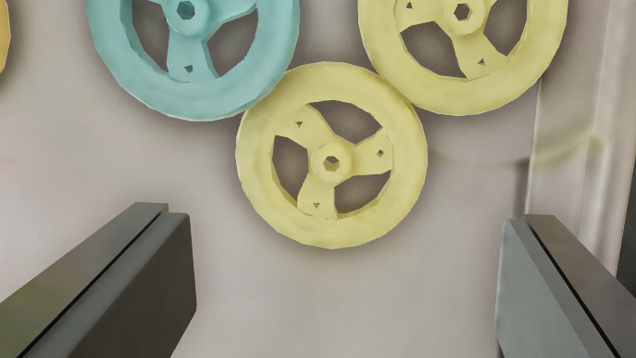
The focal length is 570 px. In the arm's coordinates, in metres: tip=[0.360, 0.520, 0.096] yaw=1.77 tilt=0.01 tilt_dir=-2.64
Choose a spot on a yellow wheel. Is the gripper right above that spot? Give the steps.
Yellow wheel: at (370, 219)
Where the gripper would land: (354, 205)
Error right in the image ≈ 0.003 m
Error up in the image ≈ -0.001 m
Image right, in the arm's axes = (cos(yaw), sin(yaw)) = (cos(1.77), sin(1.77)) = (-0.198, 0.980)
Image up, in the arm's axes = (-sin(yaw), cos(yaw)) = (-0.980, -0.198)
Move = error right · image right + error up · image up = 0.003 · (-0.198, 0.980) + (-0.001) · (-0.980, -0.198) = (0.000, 0.003) m
Goal = tip + move = (0.360, 0.520) + (0.000, 0.003) = (0.360, 0.523) m
Distance to move = √(0.000² + 0.003²) = 0.003 m
Lined up (within 0.02 m)? 0.003 < 0.02, so yes
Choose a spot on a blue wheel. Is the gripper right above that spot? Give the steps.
Blue wheel: at (266, 59)
Where the gripper would land: (354, 205)
Error right in the image ≈ -0.013 m
Error up in the image ≈ 0.024 m
Image right, in the arm's axes = (cos(yaw), sin(yaw)) = (cos(1.77), sin(1.77)) = (-0.198, 0.980)
Image up, in the arm's axes = (-sin(yaw), cos(yaw)) = (-0.980, -0.198)
Move = error right · image right + error up · image up = -0.013 · (-0.198, 0.980) + 0.024 · (-0.980, -0.198) = (-0.021, -0.017) m
Goal = tip + move = (0.360, 0.520) + (-0.021, -0.017) = (0.339, 0.503) m
Distance to move = √((-0.021)² + (-0.017)²) = 0.027 m
Lined up (within 0.02 m)? 0.027 ≥ 0.02, so no
